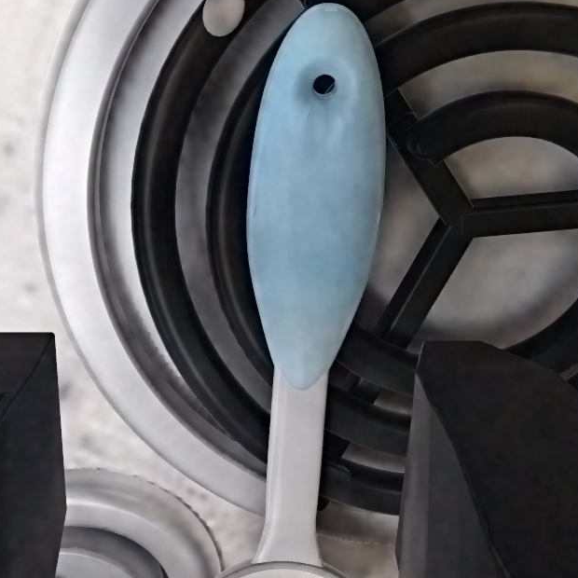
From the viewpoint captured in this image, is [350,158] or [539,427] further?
[350,158]

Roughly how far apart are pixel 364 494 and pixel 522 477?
0.270ft

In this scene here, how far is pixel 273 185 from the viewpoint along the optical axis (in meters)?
0.099

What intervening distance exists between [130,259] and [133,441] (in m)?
0.042

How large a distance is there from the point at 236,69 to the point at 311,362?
0.152 ft

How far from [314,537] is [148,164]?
6.8 centimetres

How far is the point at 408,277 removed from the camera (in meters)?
0.124

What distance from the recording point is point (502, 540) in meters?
0.045

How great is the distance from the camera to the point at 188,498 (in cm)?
15.1

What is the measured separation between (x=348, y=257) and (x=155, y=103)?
35 mm

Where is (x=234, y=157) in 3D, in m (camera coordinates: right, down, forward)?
(-0.008, -0.019, 0.104)

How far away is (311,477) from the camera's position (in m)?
0.122

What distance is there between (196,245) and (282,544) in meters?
0.052

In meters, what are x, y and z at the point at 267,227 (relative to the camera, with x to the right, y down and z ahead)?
(-0.003, -0.009, 0.102)

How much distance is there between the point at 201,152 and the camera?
0.116 m

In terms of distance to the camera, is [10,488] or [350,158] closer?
[10,488]

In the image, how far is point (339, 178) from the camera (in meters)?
0.099

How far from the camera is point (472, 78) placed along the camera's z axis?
0.373 feet

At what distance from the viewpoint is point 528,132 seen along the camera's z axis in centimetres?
10.6

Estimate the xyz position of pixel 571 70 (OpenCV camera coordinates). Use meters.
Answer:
(0.044, -0.034, 0.114)
